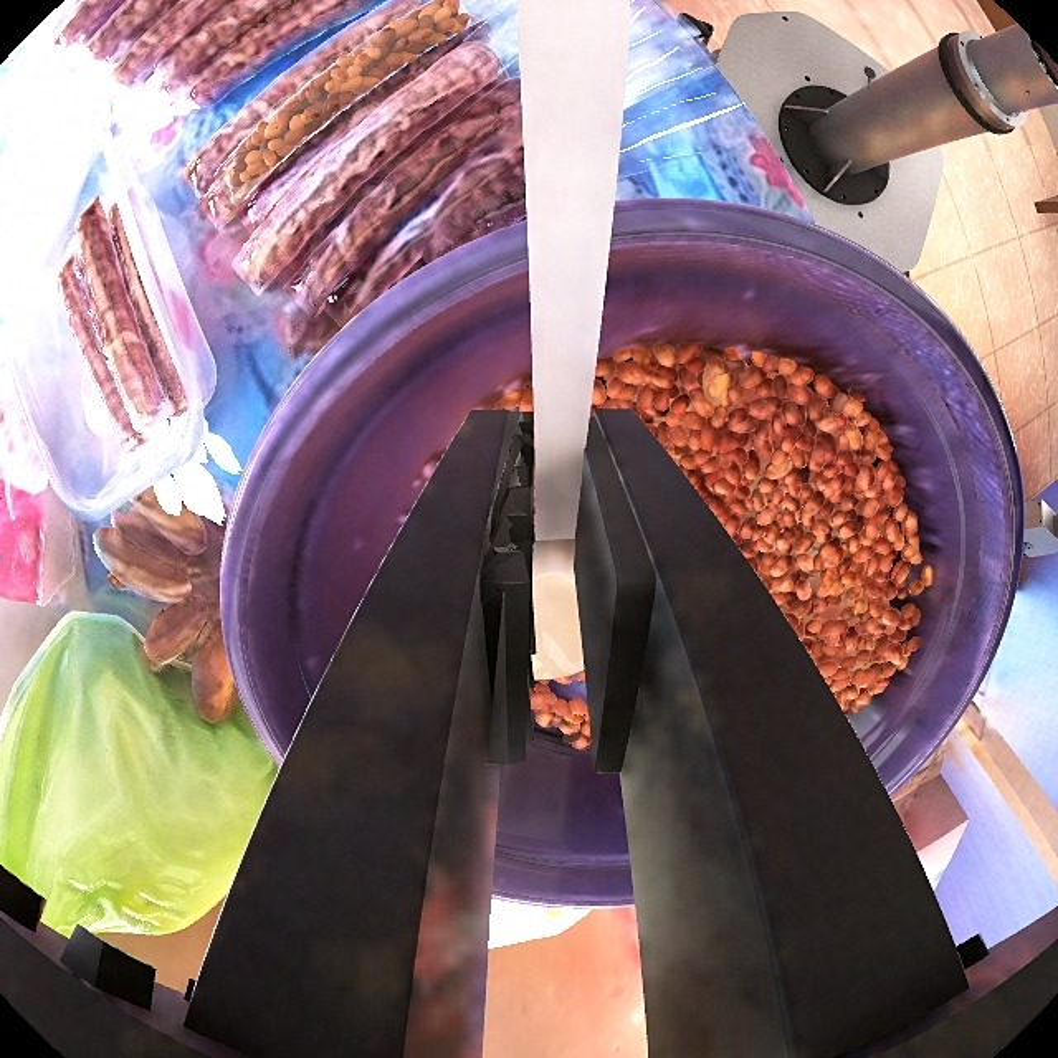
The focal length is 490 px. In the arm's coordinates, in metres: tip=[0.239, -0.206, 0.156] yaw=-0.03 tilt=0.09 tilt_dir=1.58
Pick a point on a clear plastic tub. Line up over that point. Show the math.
Clear plastic tub: pixel (45, 362)
Going straight down, the gripper lands at: (544, 392)
Error right in the image ~ -0.292 m
Error up in the image ~ 0.054 m
Image right, in the arm's axes = (cos(yaw), sin(yaw)) = (cos(-0.03), sin(-0.03)) = (1.000, -0.030)
Image up, in the arm's axes = (-sin(yaw), cos(yaw)) = (0.030, 1.000)
Move = error right * image right + error up * image up = -0.292 * (1.000, -0.030) + 0.054 * (0.030, 1.000) = (-0.290, 0.063) m
Goal = tip + move = (0.239, -0.206) + (-0.290, 0.063) = (-0.051, -0.143) m
Length of the move = sqrt((-0.290)**2 + 0.063**2) = 0.297 m
Lined up to begin with (within 0.02 m)? 0.297 >= 0.02, so no
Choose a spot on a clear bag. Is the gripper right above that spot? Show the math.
Clear bag: pixel (260, 152)
Going straight down, the gripper lands at: (544, 392)
Error right in the image ~ -0.114 m
Error up in the image ~ 0.117 m
Image right, in the arm's axes = (cos(yaw), sin(yaw)) = (cos(-0.03), sin(-0.03)) = (1.000, -0.030)
Image up, in the arm's axes = (-sin(yaw), cos(yaw)) = (0.030, 1.000)
Move = error right * image right + error up * image up = -0.114 * (1.000, -0.030) + 0.117 * (0.030, 1.000) = (-0.110, 0.120) m
Goal = tip + move = (0.239, -0.206) + (-0.110, 0.120) = (0.129, -0.086) m
Length of the move = sqrt((-0.110)**2 + 0.120**2) = 0.163 m
Lined up (within 0.02 m)? 0.163 >= 0.02, so no
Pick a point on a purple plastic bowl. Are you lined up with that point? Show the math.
Purple plastic bowl: pixel (967, 467)
Going straight down, the gripper lands at: (544, 392)
Error right in the image ~ 0.169 m
Error up in the image ~ -0.008 m
Image right, in the arm's axes = (cos(yaw), sin(yaw)) = (cos(-0.03), sin(-0.03)) = (1.000, -0.030)
Image up, in the arm's axes = (-sin(yaw), cos(yaw)) = (0.030, 1.000)
Move = error right * image right + error up * image up = 0.169 * (1.000, -0.030) + (-0.008) * (0.030, 1.000) = (0.169, -0.013) m
Goal = tip + move = (0.239, -0.206) + (0.169, -0.013) = (0.408, -0.219) m
Length of the move = sqrt(0.169**2 + (-0.013)**2) = 0.169 m
Lined up (within 0.02 m)? 0.169 >= 0.02, so no
